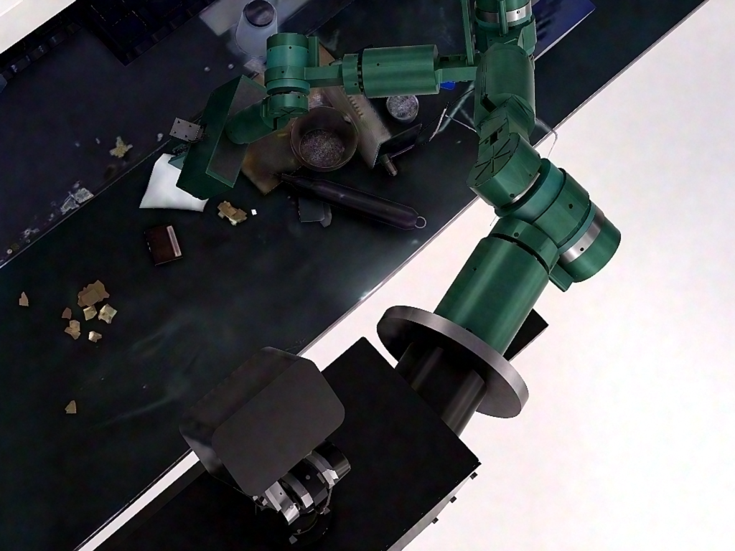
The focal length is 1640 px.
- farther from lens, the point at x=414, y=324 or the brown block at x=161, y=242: the brown block at x=161, y=242
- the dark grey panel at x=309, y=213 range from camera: 2.32 m
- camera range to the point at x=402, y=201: 2.35 m
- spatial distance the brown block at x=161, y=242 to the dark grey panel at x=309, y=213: 0.21 m
